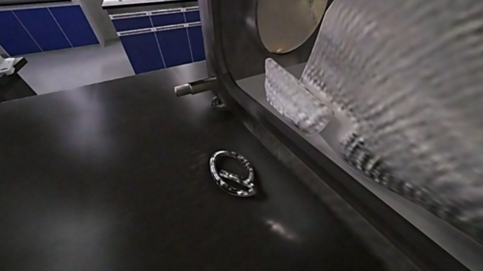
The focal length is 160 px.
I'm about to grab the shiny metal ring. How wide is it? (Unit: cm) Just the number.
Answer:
4.2
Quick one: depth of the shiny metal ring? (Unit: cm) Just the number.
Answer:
16.3
